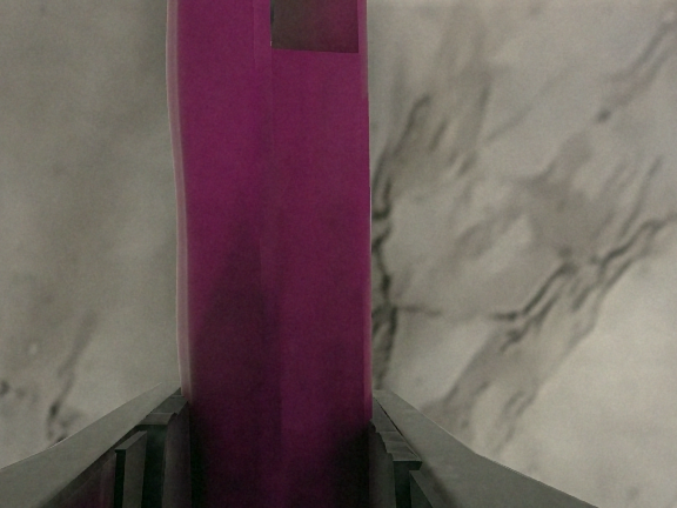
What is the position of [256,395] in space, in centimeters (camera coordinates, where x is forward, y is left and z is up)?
(8.5, 0.8, -1.4)

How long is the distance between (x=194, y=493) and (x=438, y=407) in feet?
0.212

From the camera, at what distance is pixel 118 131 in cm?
13.4

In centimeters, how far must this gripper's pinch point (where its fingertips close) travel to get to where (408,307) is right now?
4.1

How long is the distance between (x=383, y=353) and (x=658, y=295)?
0.156 feet

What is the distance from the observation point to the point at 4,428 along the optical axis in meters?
0.149

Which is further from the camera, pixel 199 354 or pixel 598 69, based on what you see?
pixel 598 69

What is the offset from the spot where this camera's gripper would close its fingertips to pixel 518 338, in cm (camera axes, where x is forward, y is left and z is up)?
(3.7, -3.9, 0.1)

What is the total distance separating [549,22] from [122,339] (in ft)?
0.287

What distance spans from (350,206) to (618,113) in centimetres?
6.6

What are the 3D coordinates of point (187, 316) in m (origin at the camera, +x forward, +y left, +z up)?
(0.091, 0.017, -0.007)

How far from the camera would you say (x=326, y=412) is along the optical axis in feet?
0.286

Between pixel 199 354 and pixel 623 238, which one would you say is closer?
pixel 199 354

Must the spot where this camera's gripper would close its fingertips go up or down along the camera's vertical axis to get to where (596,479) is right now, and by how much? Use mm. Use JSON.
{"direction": "down", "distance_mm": 25}

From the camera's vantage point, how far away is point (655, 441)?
15.1cm

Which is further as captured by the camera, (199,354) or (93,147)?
(93,147)

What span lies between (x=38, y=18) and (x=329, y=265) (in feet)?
0.239

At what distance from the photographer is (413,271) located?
141 millimetres

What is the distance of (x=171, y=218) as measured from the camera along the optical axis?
0.138 meters

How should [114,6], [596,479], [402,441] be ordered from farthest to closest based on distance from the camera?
[596,479], [114,6], [402,441]

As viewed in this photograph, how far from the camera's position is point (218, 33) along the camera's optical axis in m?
0.084

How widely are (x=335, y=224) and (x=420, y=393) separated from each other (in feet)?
0.227

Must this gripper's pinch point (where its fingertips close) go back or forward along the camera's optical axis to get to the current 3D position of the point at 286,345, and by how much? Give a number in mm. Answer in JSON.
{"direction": "back", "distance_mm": 24}

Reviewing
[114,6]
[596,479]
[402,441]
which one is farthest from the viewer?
[596,479]

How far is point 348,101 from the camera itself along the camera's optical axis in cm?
8.6

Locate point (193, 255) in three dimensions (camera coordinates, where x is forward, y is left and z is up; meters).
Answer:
(0.088, 0.015, 0.000)

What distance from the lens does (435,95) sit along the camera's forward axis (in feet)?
0.436
